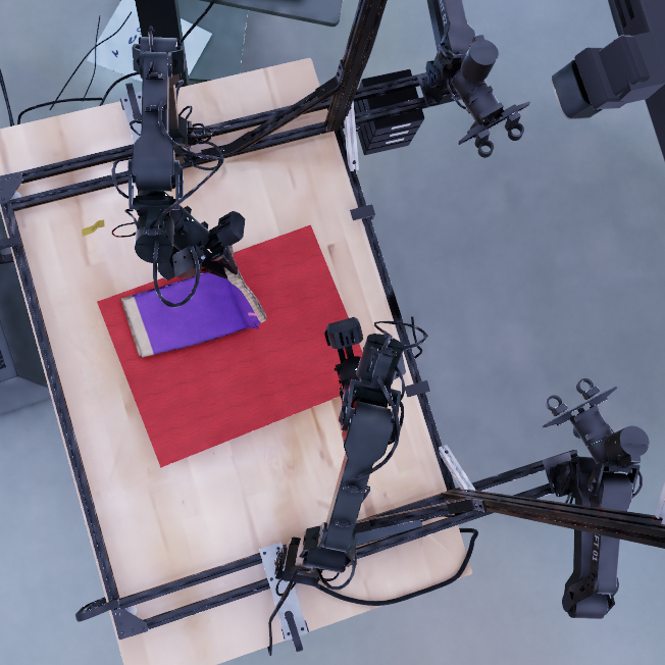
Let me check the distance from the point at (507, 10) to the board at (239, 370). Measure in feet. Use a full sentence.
The distance from the point at (507, 10) to the board at (239, 370) is 6 feet.

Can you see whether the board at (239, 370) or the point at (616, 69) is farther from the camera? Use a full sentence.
Of the pair the board at (239, 370) and the point at (616, 69), the one farther out is the board at (239, 370).

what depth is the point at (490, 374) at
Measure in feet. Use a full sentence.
The camera is separated from the point at (490, 374) by 8 feet.

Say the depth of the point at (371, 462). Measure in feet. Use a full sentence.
The point at (371, 462) has a depth from the camera of 4 feet.

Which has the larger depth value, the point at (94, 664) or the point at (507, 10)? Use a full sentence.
From the camera's viewpoint, the farther of the point at (94, 664) and the point at (507, 10) is the point at (507, 10).

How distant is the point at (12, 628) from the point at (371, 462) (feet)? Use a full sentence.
Taking depth into account, the point at (371, 462) and the point at (12, 628) are 6 feet apart.

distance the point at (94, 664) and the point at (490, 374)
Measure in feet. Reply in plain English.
Straight-line distance, the point at (94, 664) to the point at (490, 374): 5 feet.

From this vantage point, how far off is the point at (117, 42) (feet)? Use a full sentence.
The camera sees the point at (117, 42) at a depth of 8 feet.

